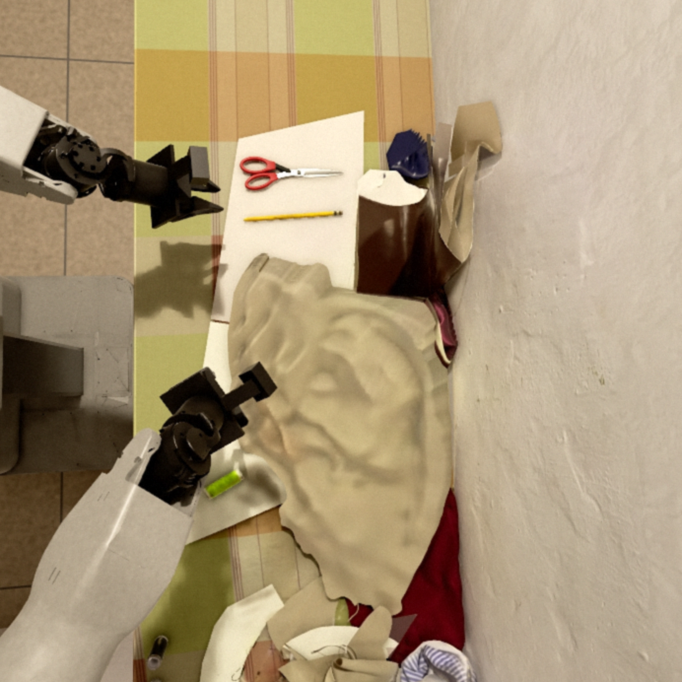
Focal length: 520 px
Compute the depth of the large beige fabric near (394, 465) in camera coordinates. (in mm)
Somewhere near 893 mm.

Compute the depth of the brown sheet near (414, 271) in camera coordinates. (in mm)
Somewhere near 956 mm.

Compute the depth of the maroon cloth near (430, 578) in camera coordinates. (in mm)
Somewhere near 910 mm.

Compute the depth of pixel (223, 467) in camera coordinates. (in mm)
Somewhere near 882 mm.

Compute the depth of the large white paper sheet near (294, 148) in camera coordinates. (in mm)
Somewhere near 951 mm.

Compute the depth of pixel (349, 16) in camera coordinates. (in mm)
Somewhere near 994 mm.

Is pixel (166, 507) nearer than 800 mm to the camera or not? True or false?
True.

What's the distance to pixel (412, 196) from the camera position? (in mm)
Its depth is about 935 mm.

